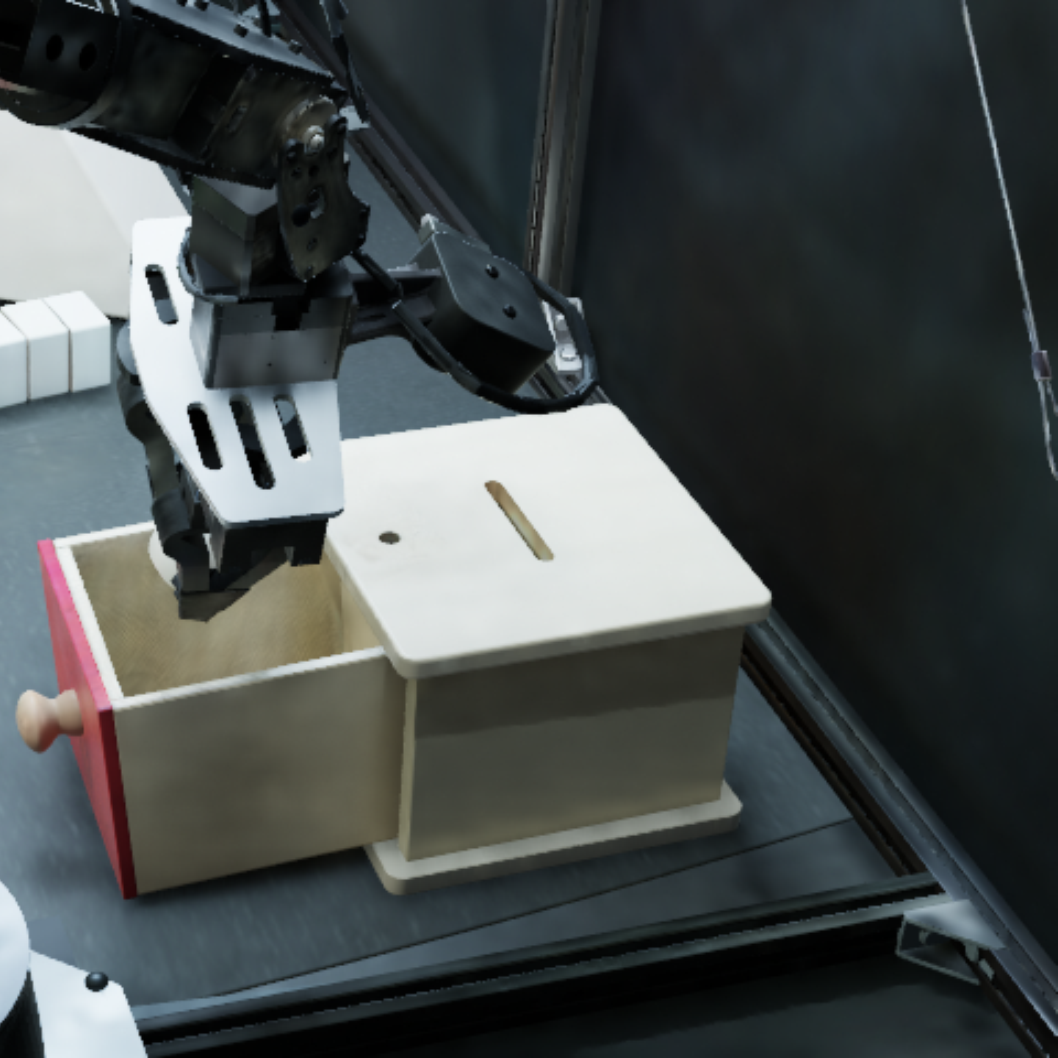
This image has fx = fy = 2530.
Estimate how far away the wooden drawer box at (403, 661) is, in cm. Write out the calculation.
Actual size ≈ 28.5 cm
Endpoints: (22, 736), (768, 591)
Apparent size = √((768 − 22)² + (736 − 591)²) = 760 px
Depth = focal length × actual size / apparent size = 2530 × 28.5 / 760 = 94.9 cm
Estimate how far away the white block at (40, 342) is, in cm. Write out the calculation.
Actual size ≈ 4.8 cm
Endpoints: (28, 302), (57, 394)
Apparent size = √((57 − 28)² + (394 − 302)²) = 96 px
Depth = focal length × actual size / apparent size = 2530 × 4.8 / 96 = 126.5 cm
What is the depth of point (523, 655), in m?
0.92
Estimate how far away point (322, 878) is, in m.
0.97
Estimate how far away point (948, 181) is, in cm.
93.0
